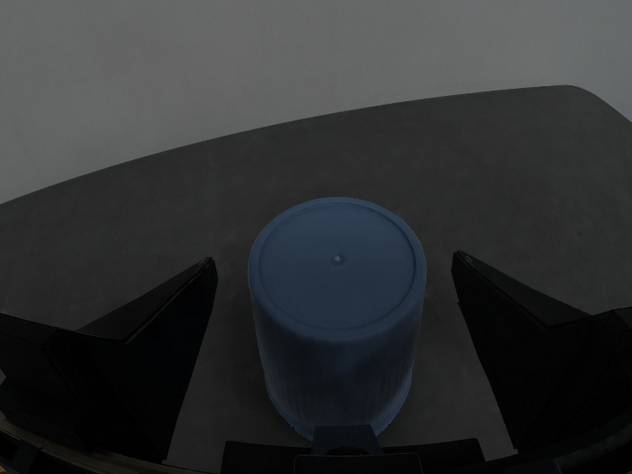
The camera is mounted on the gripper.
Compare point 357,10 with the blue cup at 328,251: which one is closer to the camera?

It looks like the blue cup at 328,251 is nearer.

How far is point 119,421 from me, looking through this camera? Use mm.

71 millimeters.

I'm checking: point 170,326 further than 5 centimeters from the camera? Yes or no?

Yes.

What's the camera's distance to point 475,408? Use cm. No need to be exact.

Looks like 20 centimeters.

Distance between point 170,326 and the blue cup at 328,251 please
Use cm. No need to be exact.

My estimate is 5 centimeters.

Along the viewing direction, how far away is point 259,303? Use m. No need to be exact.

Approximately 0.10 meters.

